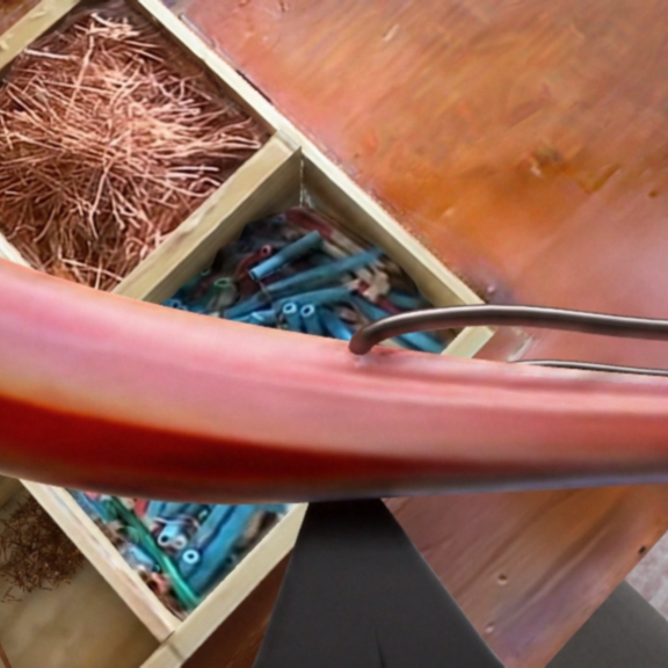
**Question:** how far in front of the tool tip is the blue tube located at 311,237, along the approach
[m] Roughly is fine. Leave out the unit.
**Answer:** 0.13

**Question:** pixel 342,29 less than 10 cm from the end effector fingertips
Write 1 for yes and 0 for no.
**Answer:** 0

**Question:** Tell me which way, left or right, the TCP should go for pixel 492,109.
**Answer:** right

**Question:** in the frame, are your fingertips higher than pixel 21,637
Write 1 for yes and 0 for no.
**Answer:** 1

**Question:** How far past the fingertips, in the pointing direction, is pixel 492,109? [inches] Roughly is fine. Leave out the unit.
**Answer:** 8

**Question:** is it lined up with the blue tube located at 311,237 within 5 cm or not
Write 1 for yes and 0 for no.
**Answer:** 1

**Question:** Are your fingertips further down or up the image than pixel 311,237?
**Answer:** down

